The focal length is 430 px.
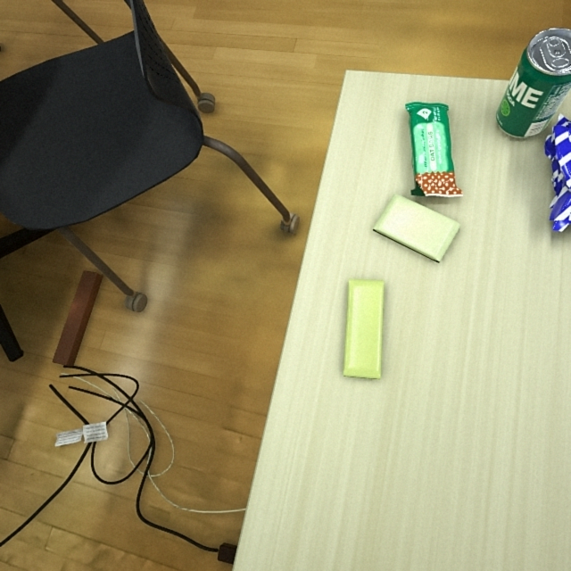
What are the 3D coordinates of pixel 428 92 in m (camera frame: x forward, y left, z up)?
(0.527, -0.176, 0.237)

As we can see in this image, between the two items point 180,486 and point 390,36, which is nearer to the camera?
point 180,486

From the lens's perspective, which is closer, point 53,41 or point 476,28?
point 476,28

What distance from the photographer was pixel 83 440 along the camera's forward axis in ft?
3.868

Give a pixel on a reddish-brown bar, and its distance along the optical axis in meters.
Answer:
[64, 350], 1.224 meters

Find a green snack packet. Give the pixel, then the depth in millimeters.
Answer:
[429,125], 487 millimeters

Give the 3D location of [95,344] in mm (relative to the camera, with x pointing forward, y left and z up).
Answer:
(1255, 557, -174)

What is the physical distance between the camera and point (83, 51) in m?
1.026

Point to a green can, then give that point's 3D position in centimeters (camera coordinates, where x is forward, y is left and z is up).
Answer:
(536, 78), at (40.9, -23.9, 19.7)

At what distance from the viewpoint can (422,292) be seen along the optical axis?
45.5 cm

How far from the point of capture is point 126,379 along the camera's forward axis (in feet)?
3.971

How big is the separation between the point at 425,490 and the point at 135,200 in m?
1.245

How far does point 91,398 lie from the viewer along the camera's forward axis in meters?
1.210

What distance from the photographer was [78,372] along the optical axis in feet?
4.060

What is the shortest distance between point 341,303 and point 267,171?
0.956m

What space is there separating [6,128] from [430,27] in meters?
1.281

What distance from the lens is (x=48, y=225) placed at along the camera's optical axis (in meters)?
0.850

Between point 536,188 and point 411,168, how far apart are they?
5.31 inches

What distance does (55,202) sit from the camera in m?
0.877

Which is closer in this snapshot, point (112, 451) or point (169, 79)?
point (169, 79)

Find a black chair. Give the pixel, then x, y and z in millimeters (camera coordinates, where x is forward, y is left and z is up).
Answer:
[95,99], at (994, 439, 431)
